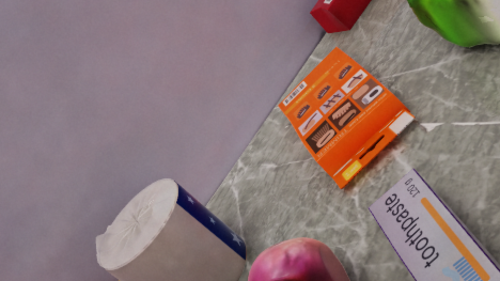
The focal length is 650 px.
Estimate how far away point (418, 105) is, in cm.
63.5
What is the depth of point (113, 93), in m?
0.743
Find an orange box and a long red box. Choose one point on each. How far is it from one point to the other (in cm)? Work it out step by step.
Orange box: at (328, 128), depth ~ 66.5 cm
Long red box: at (344, 6), depth ~ 84.5 cm
Offset in the image plane ~ 16.3 cm
Depth offset = 84.5 - 66.5 = 18.0 cm
Distance = sqrt(offset in the image plane**2 + depth offset**2) = sqrt(16.3**2 + 18.0**2) = 24.3 cm
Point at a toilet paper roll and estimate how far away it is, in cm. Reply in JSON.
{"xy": [146, 248], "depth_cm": 58.3}
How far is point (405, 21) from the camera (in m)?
0.766
